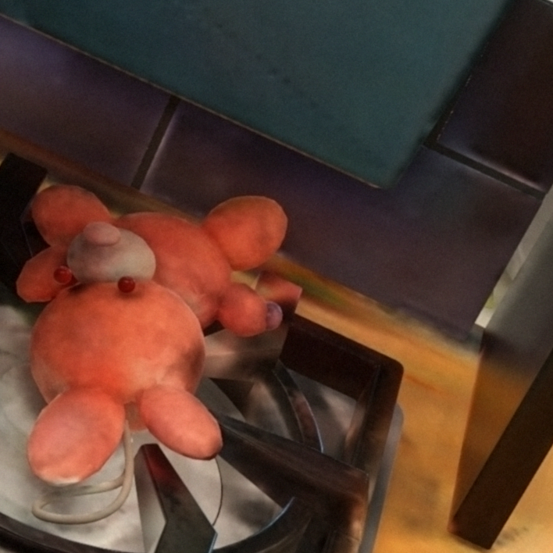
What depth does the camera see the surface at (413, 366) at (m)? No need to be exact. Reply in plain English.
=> 0.62 m, roughly.
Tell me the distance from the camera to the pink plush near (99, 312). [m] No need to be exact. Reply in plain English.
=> 0.49 m, roughly.
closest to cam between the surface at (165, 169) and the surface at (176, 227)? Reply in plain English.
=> Closer: the surface at (176, 227)
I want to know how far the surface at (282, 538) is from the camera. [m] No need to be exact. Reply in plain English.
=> Depth: 0.49 m.
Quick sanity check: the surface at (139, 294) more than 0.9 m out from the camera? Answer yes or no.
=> no
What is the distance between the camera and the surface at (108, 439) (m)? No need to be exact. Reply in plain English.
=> It's roughly 0.48 m from the lens.
